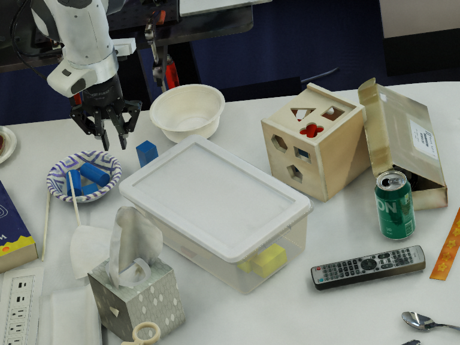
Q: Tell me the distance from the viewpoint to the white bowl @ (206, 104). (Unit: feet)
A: 11.2
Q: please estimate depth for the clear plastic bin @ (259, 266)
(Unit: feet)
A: 9.7
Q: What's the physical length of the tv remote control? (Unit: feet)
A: 0.7
